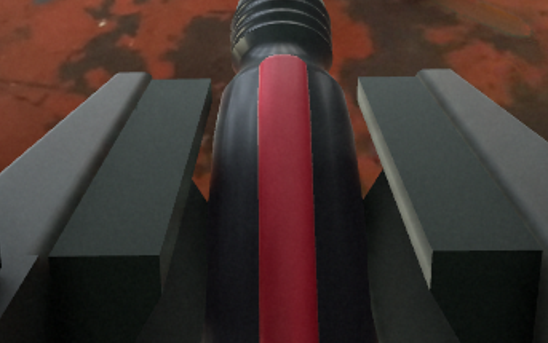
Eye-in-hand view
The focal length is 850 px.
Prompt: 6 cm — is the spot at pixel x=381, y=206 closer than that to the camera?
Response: no

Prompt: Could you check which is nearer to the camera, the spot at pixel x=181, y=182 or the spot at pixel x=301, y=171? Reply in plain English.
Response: Depth-wise, of the spot at pixel x=181, y=182 and the spot at pixel x=301, y=171, the nearer is the spot at pixel x=181, y=182.

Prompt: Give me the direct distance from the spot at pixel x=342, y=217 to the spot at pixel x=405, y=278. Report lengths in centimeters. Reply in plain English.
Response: From the spot at pixel x=342, y=217 to the spot at pixel x=405, y=278 it is 1.7 cm.

